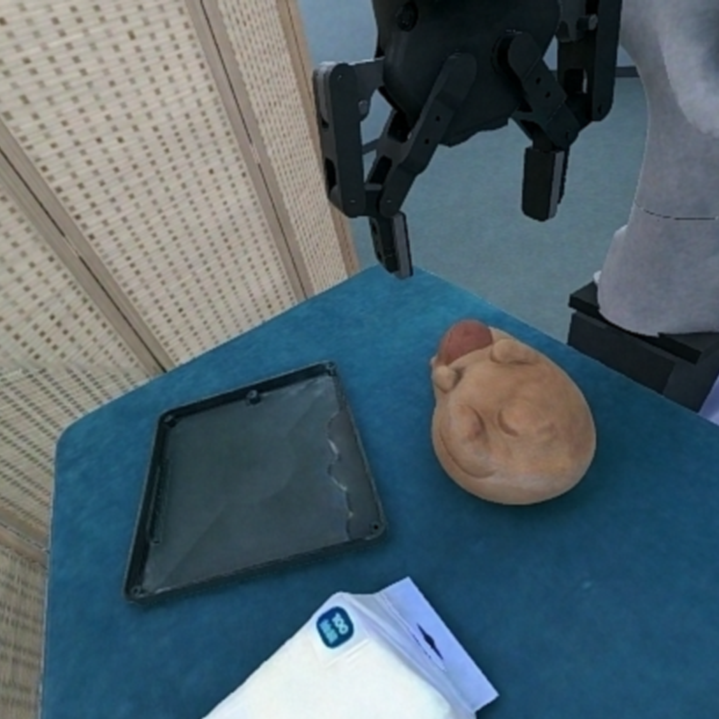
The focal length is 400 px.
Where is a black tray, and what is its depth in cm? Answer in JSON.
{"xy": [297, 429], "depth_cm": 54.4}
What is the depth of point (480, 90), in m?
0.18
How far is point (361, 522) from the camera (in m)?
0.43
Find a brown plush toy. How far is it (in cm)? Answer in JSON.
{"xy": [482, 440], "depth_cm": 33.2}
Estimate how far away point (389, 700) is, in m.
0.26
